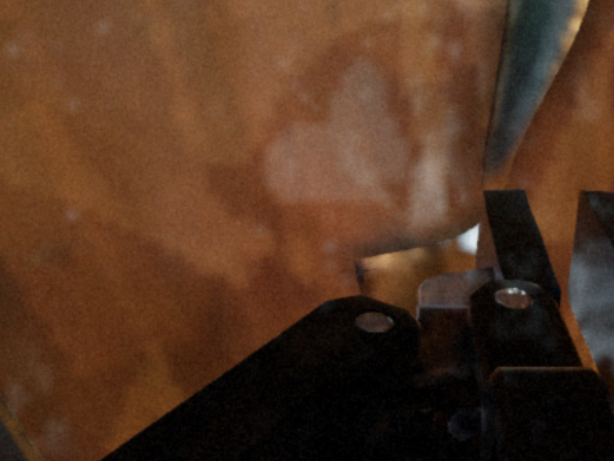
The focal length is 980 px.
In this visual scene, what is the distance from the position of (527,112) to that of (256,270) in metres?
0.12

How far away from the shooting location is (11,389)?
38.9 cm

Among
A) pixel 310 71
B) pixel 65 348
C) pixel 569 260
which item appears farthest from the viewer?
pixel 65 348

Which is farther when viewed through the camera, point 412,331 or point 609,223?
point 609,223

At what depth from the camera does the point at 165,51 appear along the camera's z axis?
0.906 feet

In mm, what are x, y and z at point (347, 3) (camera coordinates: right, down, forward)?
(11, -62, 266)

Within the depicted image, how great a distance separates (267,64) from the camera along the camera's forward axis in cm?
28.0

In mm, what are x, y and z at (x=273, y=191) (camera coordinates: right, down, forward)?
(-11, -12, 316)

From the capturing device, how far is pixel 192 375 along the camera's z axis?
0.39 meters

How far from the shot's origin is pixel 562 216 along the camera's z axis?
0.33m

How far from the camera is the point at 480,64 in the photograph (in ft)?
0.92

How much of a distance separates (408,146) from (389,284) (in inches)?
2.21

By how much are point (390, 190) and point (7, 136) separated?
0.390 feet

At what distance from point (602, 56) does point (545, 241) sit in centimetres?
7.8

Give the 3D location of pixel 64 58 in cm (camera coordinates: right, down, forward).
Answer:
(-6.8, -4.8, 27.7)

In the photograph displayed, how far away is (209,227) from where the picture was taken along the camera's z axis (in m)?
0.33

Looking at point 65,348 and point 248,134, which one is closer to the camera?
point 248,134

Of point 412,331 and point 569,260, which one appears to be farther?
point 569,260

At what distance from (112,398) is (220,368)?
4.7cm

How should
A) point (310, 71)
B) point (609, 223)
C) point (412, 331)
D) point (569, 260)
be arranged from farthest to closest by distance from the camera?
point (569, 260) → point (310, 71) → point (609, 223) → point (412, 331)

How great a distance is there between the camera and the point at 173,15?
0.27 meters

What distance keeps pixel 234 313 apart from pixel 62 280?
61 millimetres

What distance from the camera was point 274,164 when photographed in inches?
12.10
